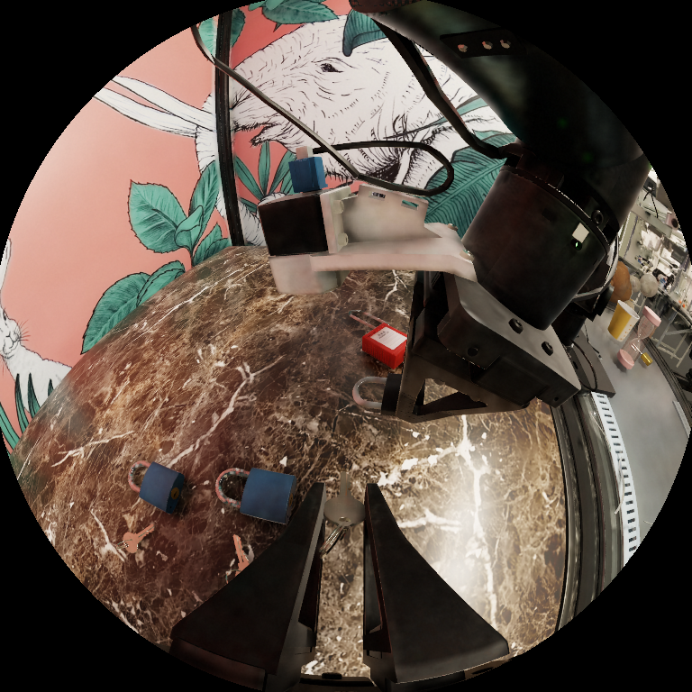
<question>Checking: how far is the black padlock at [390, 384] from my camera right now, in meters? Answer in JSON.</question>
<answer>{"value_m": 0.165}</answer>
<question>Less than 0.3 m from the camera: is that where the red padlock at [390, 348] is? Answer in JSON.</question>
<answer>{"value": true}</answer>
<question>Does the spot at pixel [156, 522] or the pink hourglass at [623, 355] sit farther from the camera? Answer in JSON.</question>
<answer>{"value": "pink hourglass at [623, 355]"}</answer>
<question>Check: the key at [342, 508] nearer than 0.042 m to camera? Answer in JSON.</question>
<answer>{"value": false}</answer>
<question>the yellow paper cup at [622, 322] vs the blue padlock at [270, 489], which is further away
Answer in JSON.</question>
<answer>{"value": "yellow paper cup"}</answer>
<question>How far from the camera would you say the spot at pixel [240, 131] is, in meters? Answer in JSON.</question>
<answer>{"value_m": 0.446}</answer>
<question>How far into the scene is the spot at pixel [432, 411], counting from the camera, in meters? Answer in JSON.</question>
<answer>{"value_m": 0.132}</answer>
